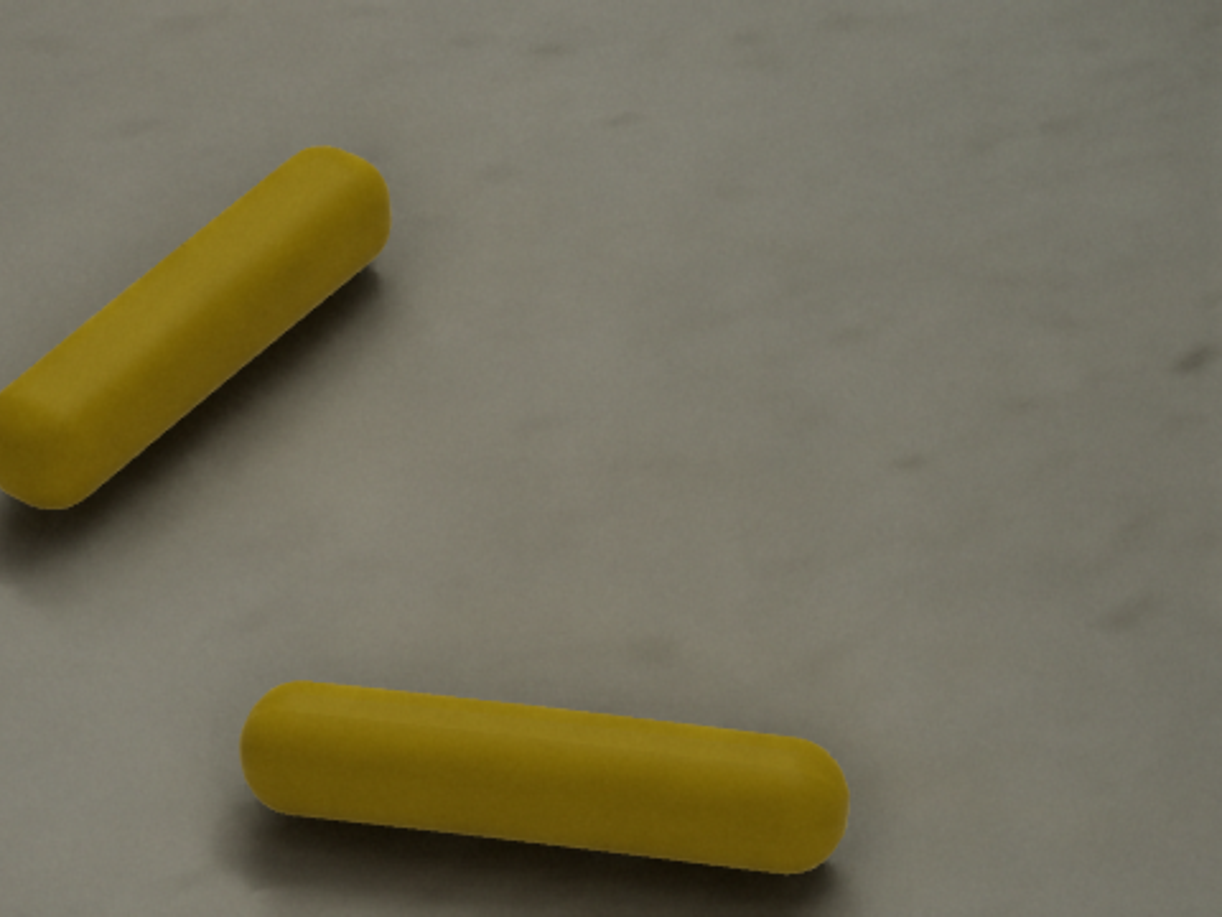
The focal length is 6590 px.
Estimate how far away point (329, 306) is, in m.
0.622
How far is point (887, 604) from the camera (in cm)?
58.5
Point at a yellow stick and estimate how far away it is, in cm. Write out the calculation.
Position in the image: (729, 773)
Endpoints: (239, 739), (849, 812)
Span in the image = √((849 - 239)² + (812 - 739)²) = 614 px
Actual span ≈ 5.3 cm
Distance from the camera = focal length × actual span / span in the image = 6590 × 5.3 / 614 = 56.9 cm
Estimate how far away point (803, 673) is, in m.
0.579
